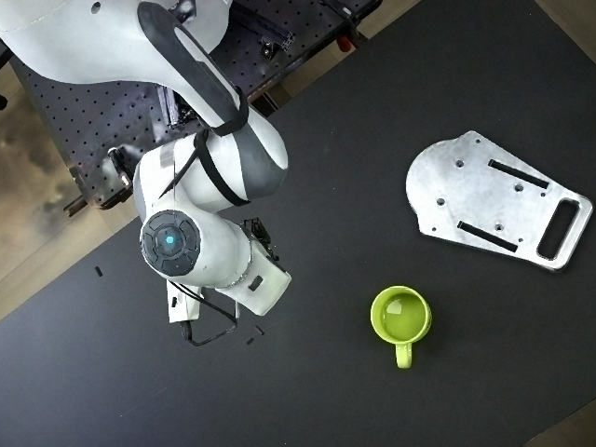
Q1. Where along the depth axis is pixel column 386, row 255, counting from the camera?
A1. 106.2 centimetres

Q2. Find the distance between the yellow green mug at column 399, row 312 and the camera.
A2. 103.0 centimetres

Q3. Which lies at a shorter distance from the camera: pixel column 166, row 117 or the silver metal plate at column 488, row 202?
A3. The silver metal plate at column 488, row 202

Q4. How far apart, point to point, are the yellow green mug at column 399, row 312 and the silver metal plate at column 488, row 202?
A4. 22.7 centimetres

Q5. In this photo, does pixel column 399, row 3 lie less than 82 centimetres from the point the shot was taken from? Write 1 for yes and 0 for no.
A5. 0

Q6. Can you tell if pixel column 332, row 364 is more than 250 centimetres away from the camera? Write 1 for yes and 0 for no.
A6. 0

Q7. the camera and pixel column 346, row 385 more than 300 centimetres apart? Write 1 for yes and 0 for no.
A7. 0

